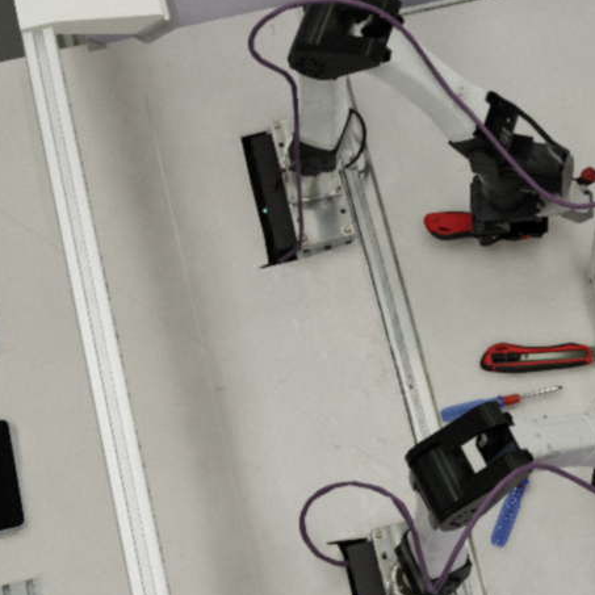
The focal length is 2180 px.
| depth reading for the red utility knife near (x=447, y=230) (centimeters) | 296 |
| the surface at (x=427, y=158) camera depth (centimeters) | 305 |
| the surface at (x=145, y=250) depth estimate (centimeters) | 301 |
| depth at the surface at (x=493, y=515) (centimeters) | 282 |
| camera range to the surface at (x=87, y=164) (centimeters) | 307 |
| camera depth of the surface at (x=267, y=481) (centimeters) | 286 |
